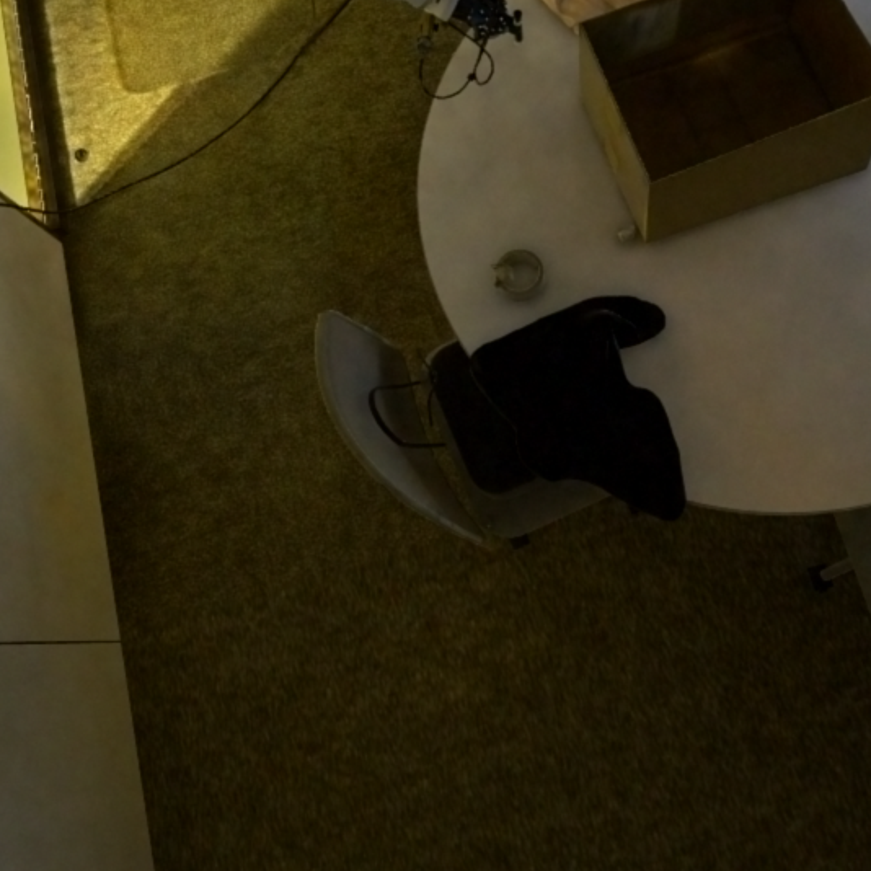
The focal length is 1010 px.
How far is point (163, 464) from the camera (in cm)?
279.3
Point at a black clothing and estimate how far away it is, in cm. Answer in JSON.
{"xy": [618, 449], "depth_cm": 178.6}
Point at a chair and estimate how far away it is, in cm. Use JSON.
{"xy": [406, 478], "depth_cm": 190.1}
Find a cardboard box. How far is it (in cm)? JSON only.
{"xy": [661, 129], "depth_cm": 209.2}
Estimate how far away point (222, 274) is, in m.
2.949
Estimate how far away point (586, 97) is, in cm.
209.8
